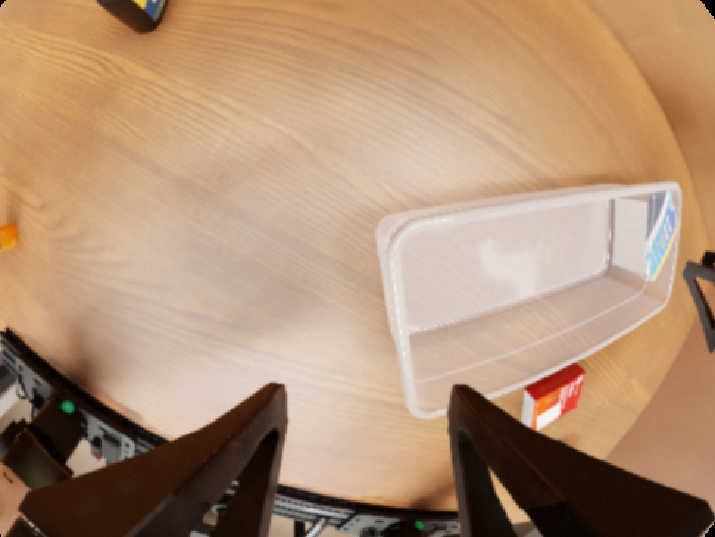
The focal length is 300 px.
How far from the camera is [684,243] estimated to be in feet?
1.06

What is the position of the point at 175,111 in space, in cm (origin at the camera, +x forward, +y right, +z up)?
(19.1, -14.6, 12.7)

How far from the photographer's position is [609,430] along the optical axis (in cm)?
43.4

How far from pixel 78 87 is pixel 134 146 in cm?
10.6

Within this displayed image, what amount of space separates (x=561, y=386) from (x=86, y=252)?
546mm

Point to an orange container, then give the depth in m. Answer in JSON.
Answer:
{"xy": [13, 239], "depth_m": 0.175}

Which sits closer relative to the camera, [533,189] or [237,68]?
[237,68]

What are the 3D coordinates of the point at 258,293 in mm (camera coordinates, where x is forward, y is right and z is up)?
(243, -83, -21)

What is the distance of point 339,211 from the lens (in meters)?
0.23

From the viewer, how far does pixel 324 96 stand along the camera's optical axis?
207 mm

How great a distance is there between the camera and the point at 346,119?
215mm

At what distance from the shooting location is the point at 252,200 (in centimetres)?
22.2

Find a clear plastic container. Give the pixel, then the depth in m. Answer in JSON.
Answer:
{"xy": [580, 264], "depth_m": 0.280}

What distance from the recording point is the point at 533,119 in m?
0.23

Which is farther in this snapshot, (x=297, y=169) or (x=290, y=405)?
(x=290, y=405)

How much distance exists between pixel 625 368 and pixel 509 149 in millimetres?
465

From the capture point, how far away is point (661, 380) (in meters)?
0.44

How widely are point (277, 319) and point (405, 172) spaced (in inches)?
6.40
